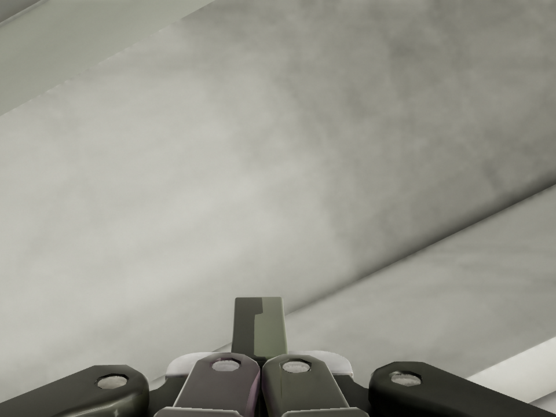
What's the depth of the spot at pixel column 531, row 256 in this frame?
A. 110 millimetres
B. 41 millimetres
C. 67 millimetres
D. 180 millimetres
D.

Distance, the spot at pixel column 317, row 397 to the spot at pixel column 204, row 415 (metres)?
0.021 metres

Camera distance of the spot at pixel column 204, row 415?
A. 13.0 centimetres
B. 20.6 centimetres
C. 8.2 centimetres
C.

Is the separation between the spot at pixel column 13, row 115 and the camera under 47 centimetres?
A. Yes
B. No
A.

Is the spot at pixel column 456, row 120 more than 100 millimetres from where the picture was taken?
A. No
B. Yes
B.

